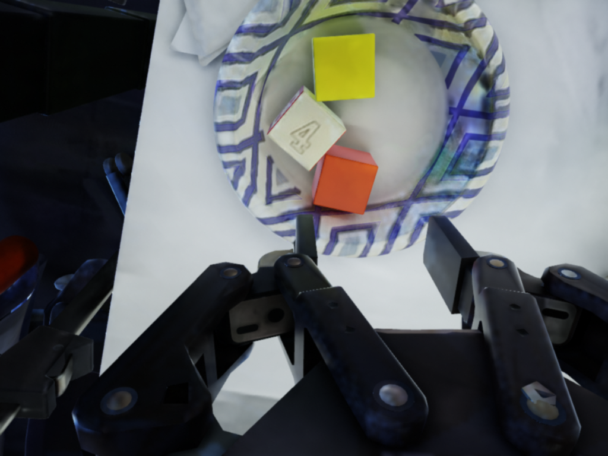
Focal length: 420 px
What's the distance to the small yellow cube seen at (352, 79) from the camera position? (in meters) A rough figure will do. 0.21 meters or so.
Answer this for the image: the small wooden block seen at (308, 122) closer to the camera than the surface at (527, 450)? Nope
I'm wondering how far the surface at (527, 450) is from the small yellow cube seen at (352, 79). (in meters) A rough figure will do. Roughly 0.18 meters in a straight line.
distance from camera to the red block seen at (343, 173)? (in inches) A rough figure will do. It's about 9 inches away.
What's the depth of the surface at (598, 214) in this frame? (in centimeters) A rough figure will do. It's roughly 27 centimeters from the lens.
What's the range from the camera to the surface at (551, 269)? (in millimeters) Somewhere near 120 millimeters.
